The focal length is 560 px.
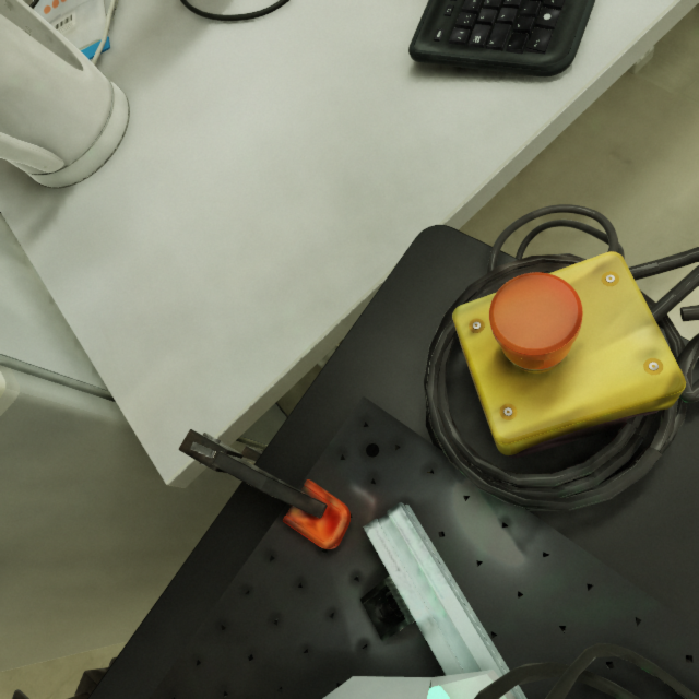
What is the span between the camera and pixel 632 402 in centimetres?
26.3

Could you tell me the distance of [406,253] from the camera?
40.0 cm

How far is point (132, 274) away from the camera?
619 millimetres

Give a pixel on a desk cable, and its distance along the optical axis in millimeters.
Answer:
[283, 2], 674 millimeters

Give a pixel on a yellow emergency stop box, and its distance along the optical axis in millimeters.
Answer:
(582,354), 277 millimeters

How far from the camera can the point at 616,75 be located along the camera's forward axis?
528mm

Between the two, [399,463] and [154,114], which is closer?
[399,463]

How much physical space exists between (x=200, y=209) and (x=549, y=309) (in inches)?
18.61

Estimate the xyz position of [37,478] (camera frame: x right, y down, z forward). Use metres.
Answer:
(-0.317, 0.132, 0.567)

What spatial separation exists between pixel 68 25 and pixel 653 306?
2.849 ft

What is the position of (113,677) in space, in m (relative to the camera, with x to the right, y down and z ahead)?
(-0.157, 0.217, 0.370)

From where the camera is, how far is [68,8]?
814 millimetres

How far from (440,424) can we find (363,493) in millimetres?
66

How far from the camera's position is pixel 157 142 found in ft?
2.208

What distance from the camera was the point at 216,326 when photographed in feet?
1.838

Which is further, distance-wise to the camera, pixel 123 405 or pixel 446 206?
pixel 123 405

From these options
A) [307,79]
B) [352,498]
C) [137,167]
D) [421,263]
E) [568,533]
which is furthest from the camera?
[137,167]

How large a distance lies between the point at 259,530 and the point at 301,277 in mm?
259

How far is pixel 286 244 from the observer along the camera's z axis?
56.4cm
